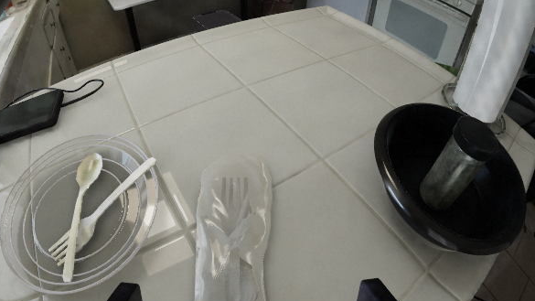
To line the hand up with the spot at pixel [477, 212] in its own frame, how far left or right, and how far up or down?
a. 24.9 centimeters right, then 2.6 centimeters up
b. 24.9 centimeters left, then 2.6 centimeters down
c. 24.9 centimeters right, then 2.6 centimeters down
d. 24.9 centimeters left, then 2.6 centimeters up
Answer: c. 24.9 centimeters right, then 2.6 centimeters down
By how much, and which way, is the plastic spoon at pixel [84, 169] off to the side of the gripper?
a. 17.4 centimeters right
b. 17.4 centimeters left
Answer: b. 17.4 centimeters left
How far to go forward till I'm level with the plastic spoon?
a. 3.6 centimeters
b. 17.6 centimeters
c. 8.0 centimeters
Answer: b. 17.6 centimeters
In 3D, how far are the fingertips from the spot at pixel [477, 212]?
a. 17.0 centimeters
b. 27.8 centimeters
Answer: b. 27.8 centimeters
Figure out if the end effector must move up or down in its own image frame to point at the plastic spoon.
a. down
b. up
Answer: b. up
